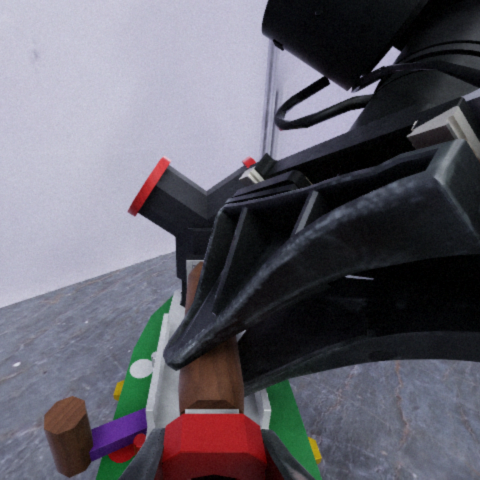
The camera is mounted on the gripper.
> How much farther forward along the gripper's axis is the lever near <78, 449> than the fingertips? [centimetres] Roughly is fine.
2 cm
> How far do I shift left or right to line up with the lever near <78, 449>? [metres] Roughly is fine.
left: 0.06 m
